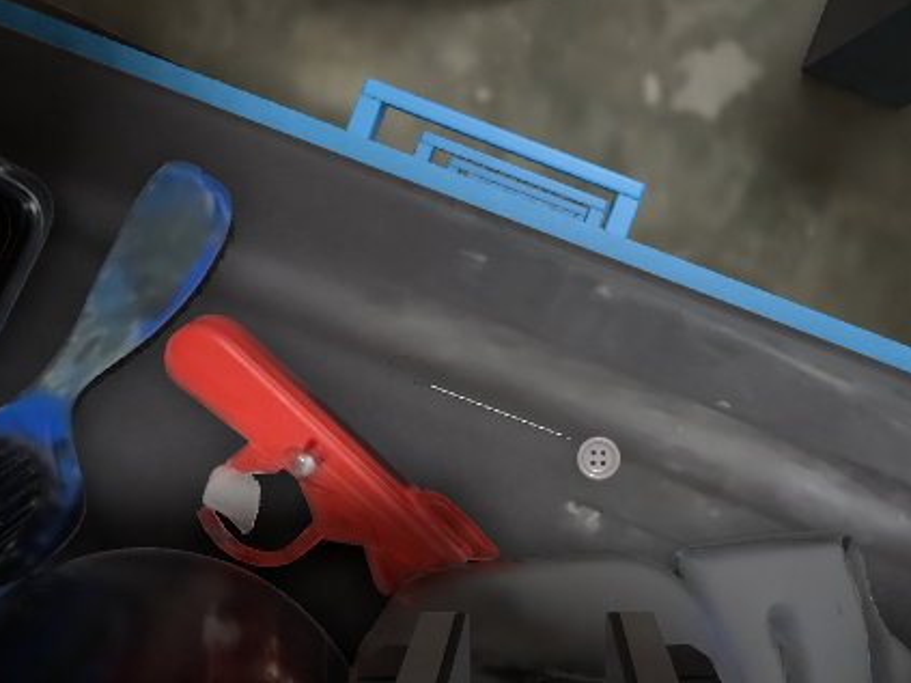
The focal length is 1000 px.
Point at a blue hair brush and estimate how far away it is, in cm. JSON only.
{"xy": [11, 511], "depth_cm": 24.2}
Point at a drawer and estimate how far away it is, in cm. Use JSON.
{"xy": [595, 205], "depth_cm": 60.2}
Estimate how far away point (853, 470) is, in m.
0.27
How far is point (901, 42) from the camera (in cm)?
106.4
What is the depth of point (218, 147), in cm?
26.3
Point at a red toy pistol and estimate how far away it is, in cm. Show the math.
Location: (225, 382)
Endpoints: (237, 560), (350, 425)
Span in pixels = √((350 - 237)² + (560 - 425)²) = 176 px
Actual span ≈ 4.4 cm
Distance = focal length · actual span / span in pixels = 1000 · 4.4 / 176 = 25.0 cm
